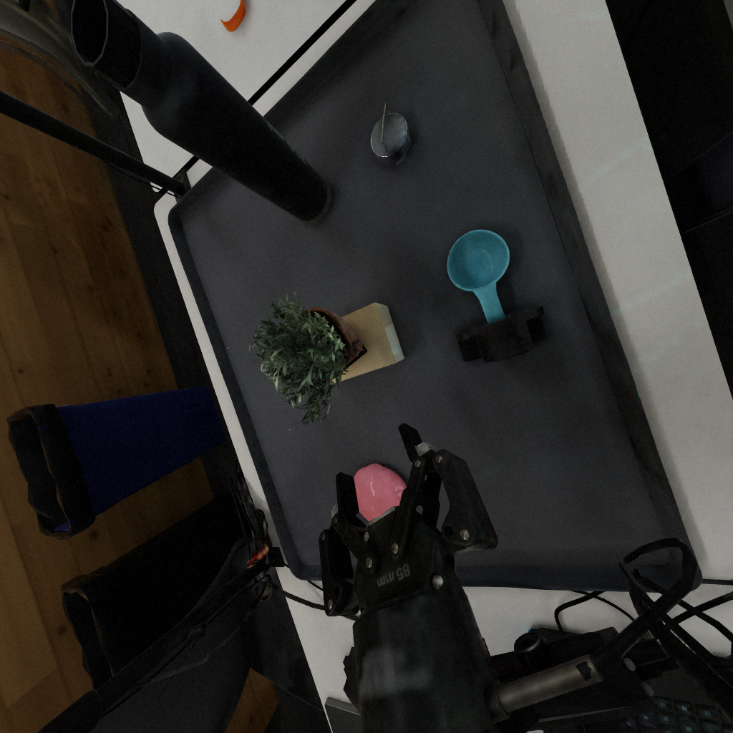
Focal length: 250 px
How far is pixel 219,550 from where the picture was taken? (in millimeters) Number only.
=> 1471
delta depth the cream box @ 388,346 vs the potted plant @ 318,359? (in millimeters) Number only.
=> 95
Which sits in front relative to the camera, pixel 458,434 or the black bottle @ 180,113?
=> black bottle @ 180,113
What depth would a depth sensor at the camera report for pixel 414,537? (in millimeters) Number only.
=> 169
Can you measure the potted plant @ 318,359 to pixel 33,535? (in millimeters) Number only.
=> 1863
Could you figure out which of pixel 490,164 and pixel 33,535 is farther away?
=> pixel 33,535
